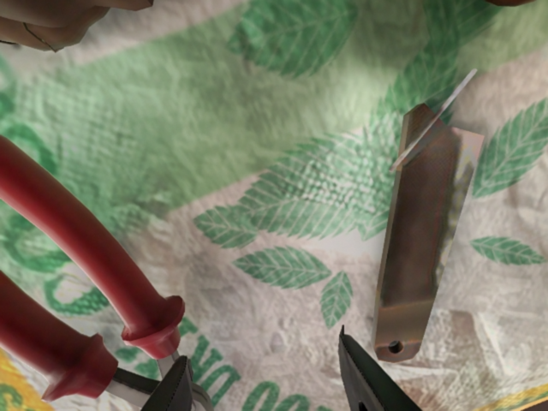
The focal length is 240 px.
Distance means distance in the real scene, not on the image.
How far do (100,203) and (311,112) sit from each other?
11.1 cm

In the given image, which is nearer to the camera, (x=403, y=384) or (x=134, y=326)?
(x=134, y=326)

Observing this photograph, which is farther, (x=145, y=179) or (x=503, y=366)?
(x=503, y=366)

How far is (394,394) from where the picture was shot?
0.06 meters

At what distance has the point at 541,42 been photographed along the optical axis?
10.6 centimetres

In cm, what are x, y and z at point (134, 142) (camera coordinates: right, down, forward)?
(-6.6, -2.9, 11.1)

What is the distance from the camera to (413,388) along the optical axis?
149 mm

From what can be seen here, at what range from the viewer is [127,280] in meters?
0.10

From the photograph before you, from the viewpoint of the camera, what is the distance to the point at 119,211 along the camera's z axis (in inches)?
4.64

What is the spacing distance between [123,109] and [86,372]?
0.12 metres

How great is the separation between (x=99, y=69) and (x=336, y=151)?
0.11 m

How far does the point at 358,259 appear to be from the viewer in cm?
13.1

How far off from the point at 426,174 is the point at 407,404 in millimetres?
93

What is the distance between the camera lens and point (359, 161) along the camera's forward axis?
4.64 inches

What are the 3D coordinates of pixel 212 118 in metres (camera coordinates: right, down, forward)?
(-0.028, -0.040, 0.110)

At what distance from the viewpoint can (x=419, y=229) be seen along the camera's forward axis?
120 mm

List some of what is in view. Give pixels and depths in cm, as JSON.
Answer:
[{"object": "red handled cutting pliers", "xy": [141, 322], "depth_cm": 10.6}, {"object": "short flat metal bar", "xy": [421, 183], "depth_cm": 11.5}]

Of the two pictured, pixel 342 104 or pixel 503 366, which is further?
pixel 503 366
